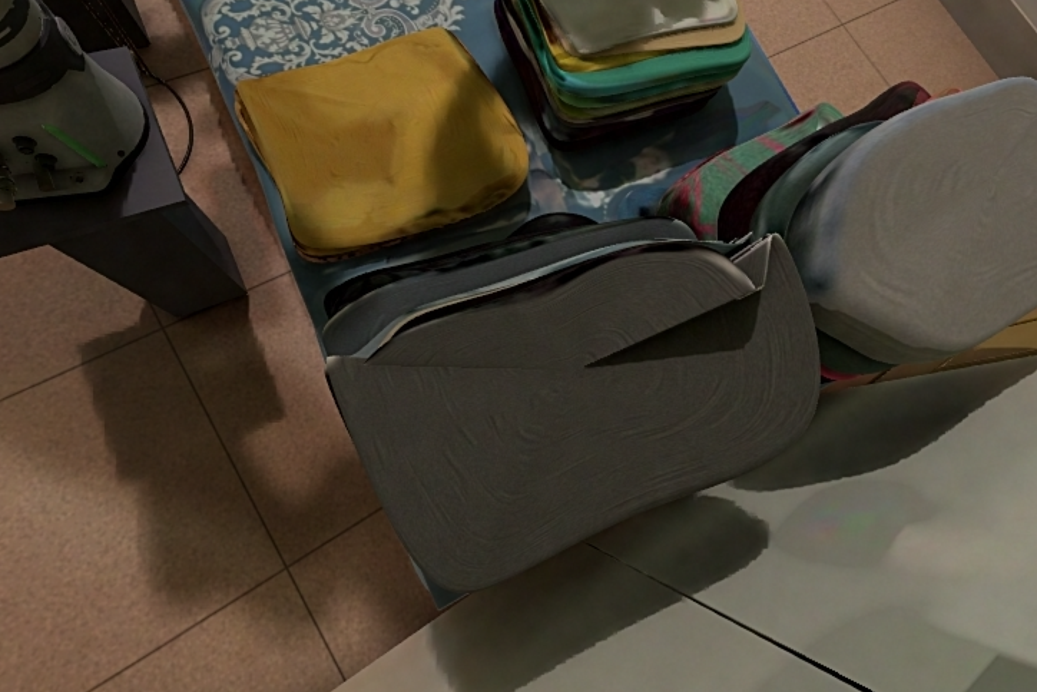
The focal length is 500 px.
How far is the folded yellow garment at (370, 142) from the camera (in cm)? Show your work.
True span ~ 30.2 cm
Endpoints: (270, 175), (503, 101)
Span in the image = sqrt((503 - 270)**2 + (175 - 101)**2) = 244 px
Distance from the camera = focal length * true span / span in the image = 500 * 30.2 / 244 = 61.9 cm
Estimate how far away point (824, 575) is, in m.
0.400
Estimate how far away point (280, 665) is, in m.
0.862
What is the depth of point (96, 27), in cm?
100.6
